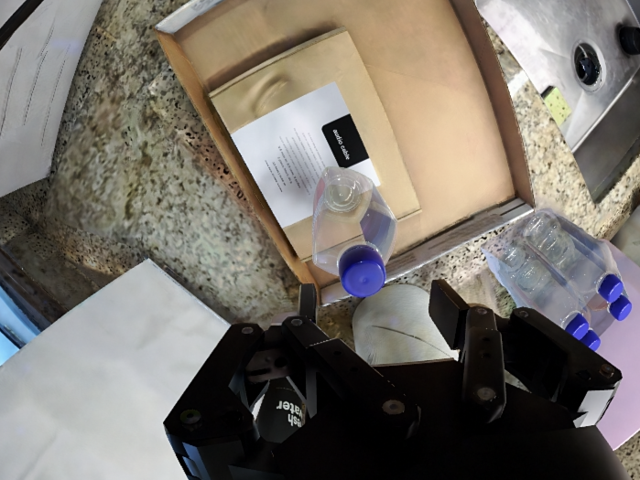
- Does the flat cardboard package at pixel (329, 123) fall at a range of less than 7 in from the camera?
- No
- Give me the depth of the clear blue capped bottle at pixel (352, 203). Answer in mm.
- ~235 mm
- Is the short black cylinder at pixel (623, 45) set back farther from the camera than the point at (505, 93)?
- Yes
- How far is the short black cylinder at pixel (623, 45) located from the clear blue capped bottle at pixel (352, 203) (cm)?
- ~77.4 cm
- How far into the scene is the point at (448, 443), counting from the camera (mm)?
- ~60 mm
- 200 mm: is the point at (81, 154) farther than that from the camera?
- Yes
